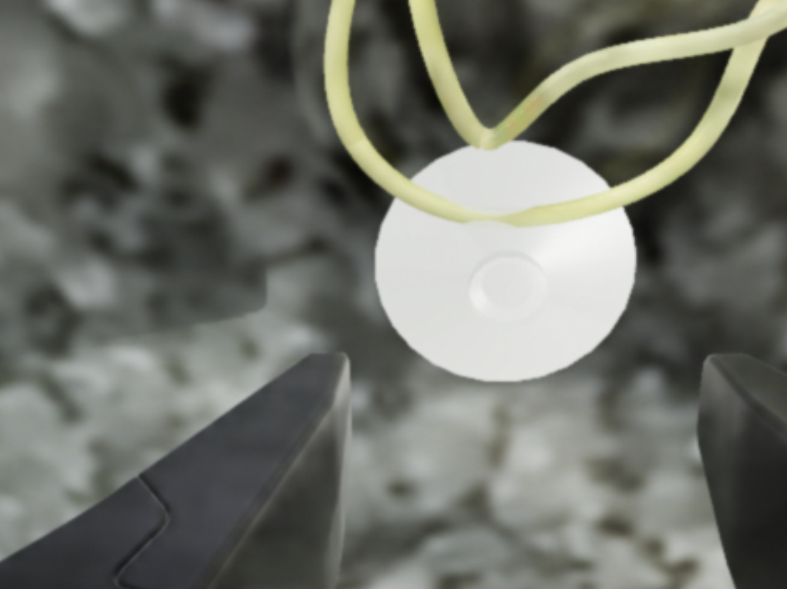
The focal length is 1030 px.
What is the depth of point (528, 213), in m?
0.122
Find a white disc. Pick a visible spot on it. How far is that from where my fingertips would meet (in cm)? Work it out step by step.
Where the fingertips would meet: pixel (523, 401), depth ≈ 11.0 cm
White disc: pixel (499, 297), depth ≈ 12.0 cm
Ahead = object depth - fingertip depth = 12.0 - 11.0 = 1.0 cm
Right of the fingertips ≈ -0.1 cm
Down from the fingertips ≈ -1.1 cm
Distance = sqrt(ahead^2 + right^2 + down^2) = sqrt(1.0^2 + (-0.1)^2 + (-1.1)^2) = 1.5 cm
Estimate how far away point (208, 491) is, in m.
0.074
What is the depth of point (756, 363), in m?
0.102
